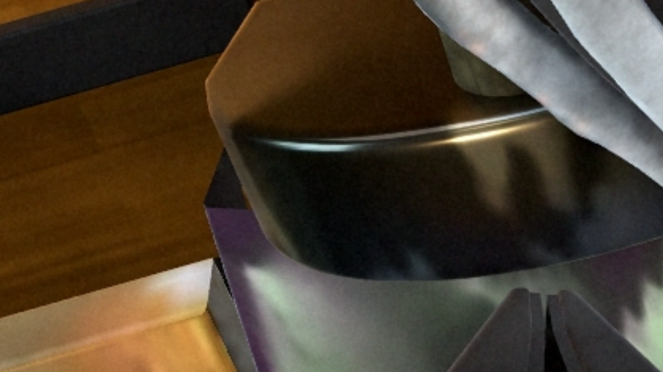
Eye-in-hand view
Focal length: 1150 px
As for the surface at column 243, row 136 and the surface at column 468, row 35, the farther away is the surface at column 243, row 136.
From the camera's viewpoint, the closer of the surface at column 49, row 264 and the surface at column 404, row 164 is the surface at column 404, row 164.
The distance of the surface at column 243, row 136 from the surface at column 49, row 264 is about 1139 mm.
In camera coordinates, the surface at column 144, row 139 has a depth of 1208 mm.
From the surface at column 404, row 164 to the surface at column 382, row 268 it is 22 mm.
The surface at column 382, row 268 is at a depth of 183 mm.
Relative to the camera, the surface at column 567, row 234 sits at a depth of 170 mm.
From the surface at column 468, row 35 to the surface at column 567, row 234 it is 38 mm.
